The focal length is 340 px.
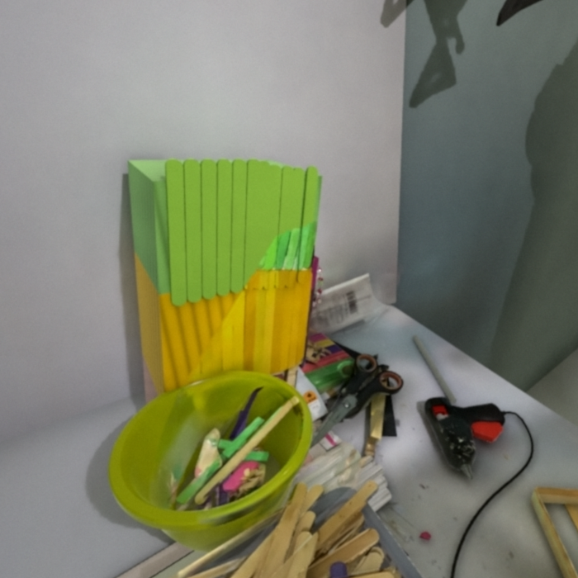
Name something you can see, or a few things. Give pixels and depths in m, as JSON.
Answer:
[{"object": "green-yellow block", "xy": [209, 307], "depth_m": 0.285}, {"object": "popsicle stick", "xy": [295, 564], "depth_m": 0.186}]

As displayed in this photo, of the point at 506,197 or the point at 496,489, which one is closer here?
the point at 496,489

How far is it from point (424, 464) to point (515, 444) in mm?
107

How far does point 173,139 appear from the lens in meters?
0.351

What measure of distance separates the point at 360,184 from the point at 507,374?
1.055 m

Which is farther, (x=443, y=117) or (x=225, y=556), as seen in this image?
(x=443, y=117)

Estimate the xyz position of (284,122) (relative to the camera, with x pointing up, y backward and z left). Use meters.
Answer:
(0.180, -0.389, -0.005)

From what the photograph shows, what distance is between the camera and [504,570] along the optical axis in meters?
0.224

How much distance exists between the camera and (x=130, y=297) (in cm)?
38.9

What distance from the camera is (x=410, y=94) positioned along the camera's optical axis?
0.452 m

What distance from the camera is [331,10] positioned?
0.366 m

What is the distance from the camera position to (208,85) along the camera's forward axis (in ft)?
1.134

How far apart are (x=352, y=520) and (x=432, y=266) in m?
0.513

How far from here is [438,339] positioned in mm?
493

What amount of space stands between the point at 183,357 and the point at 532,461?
0.345 m

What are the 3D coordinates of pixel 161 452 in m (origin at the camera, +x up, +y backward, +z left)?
(-0.124, -0.283, 0.088)

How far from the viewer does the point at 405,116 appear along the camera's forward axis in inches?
18.17

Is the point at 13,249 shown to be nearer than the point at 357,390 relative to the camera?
Yes
